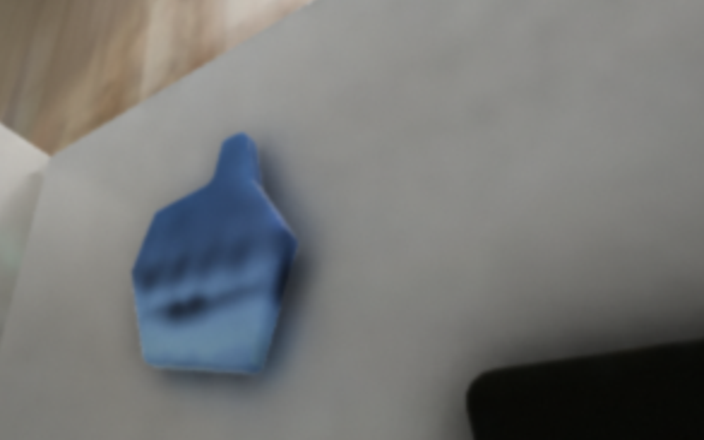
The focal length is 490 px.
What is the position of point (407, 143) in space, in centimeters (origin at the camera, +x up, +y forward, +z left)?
(1.8, 13.3, -1.0)

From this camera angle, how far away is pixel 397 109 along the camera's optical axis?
0.458 ft

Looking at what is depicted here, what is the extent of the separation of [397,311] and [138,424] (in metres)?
0.078

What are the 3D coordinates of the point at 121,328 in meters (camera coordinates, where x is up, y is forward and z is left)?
(-0.035, 0.143, 0.075)

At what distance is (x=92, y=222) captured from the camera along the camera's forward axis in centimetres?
17.7

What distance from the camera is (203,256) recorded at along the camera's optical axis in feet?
0.426

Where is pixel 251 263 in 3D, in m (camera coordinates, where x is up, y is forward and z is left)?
(-0.011, 0.122, 0.027)

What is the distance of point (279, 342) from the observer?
0.390 feet

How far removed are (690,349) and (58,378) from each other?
0.521 feet

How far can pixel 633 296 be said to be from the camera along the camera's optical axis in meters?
0.100

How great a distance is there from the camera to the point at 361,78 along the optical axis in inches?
5.93

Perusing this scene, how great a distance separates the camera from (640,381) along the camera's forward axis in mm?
78

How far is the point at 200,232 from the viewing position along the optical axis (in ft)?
0.442

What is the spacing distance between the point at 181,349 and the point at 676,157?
0.341 ft

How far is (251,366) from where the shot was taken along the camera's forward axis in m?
0.111

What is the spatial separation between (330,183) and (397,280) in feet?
0.113

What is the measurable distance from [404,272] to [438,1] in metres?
0.078
